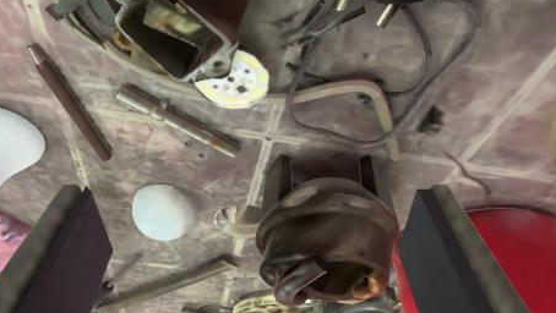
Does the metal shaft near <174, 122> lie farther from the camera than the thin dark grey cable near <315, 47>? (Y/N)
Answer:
Y
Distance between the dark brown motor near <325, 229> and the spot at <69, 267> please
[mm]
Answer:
183 millimeters or so.
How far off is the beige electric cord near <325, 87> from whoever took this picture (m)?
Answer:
Approximately 0.229 meters.
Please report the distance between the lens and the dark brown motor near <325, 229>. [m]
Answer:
Its depth is about 0.241 meters.
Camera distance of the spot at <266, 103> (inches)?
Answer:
Approximately 9.6 inches.
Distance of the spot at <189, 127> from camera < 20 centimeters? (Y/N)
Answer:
N
